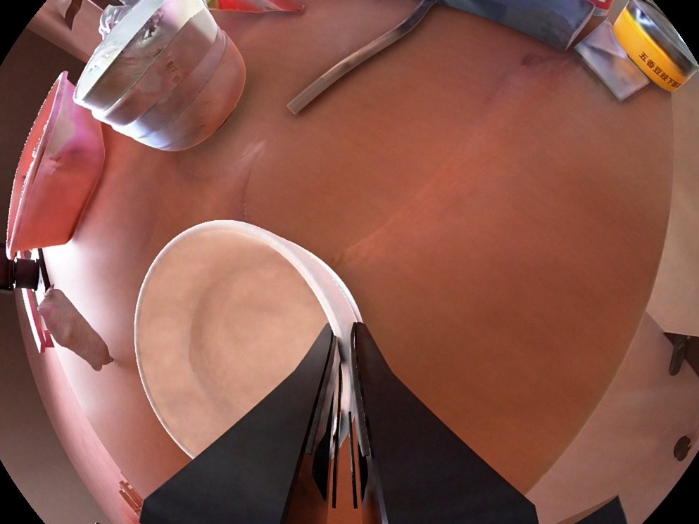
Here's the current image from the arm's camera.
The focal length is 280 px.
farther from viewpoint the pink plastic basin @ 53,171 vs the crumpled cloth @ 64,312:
The pink plastic basin.
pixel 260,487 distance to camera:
2.8 centimetres.
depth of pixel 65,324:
13.6 centimetres.
